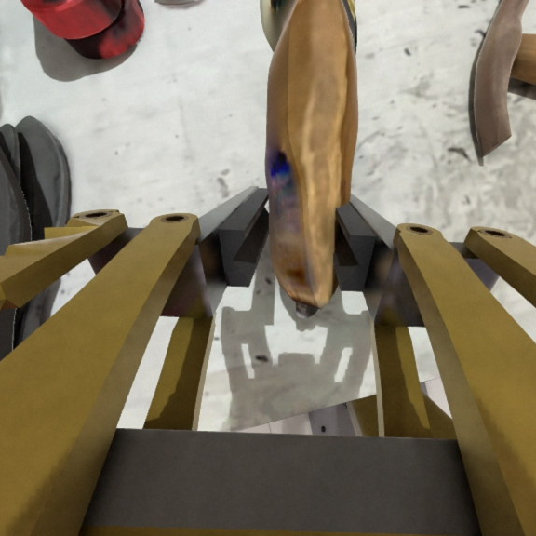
left-right and up-down from the gripper axis to the hammer @ 504,46: right: 13.3 centimeters and up: 8.7 centimeters
